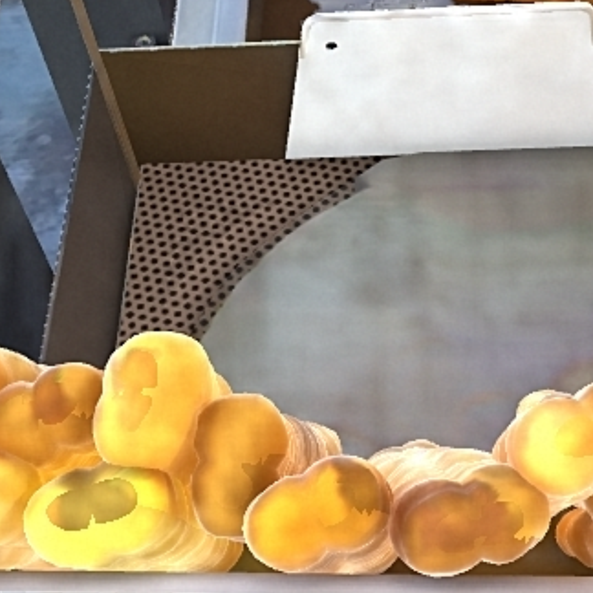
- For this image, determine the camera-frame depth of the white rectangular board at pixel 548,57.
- About 588mm.
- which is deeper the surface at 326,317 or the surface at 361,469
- The surface at 326,317.
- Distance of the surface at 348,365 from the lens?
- About 564mm.
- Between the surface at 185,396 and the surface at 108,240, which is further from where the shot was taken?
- The surface at 108,240.
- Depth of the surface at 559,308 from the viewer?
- About 572mm.
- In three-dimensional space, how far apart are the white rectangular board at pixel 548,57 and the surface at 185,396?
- About 362mm.
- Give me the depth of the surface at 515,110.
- About 620mm.
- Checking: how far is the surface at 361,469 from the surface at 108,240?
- About 348mm.
